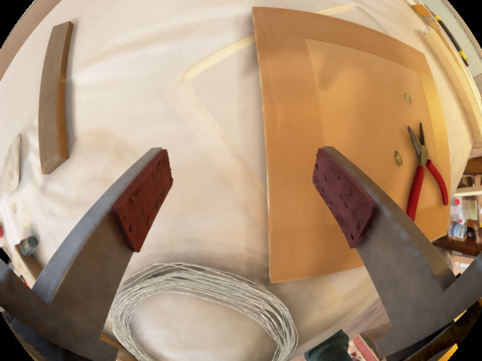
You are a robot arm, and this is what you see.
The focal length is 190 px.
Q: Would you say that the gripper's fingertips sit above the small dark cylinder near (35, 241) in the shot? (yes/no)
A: Yes.
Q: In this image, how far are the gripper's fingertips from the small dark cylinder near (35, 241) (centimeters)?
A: About 31.0 cm.
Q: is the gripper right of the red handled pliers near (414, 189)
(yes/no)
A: no
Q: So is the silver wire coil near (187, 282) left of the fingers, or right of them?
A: Left, I think.
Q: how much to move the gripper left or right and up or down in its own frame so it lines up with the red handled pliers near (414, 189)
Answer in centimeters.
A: It's 17.5 cm to the right and 4.2 cm down in the gripper's frame.
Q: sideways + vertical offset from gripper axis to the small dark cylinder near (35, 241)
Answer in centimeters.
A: The in-plane displacement from the gripper axis to the small dark cylinder near (35, 241) amounts to 28.9 cm to the left and 11.2 cm down.
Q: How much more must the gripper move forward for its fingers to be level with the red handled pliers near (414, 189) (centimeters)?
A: 3.9 cm more.
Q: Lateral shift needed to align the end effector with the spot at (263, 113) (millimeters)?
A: From here, 19 mm to the right.
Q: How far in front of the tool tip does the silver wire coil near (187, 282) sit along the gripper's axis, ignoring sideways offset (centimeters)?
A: Roughly 0.8 cm ahead of the tips.
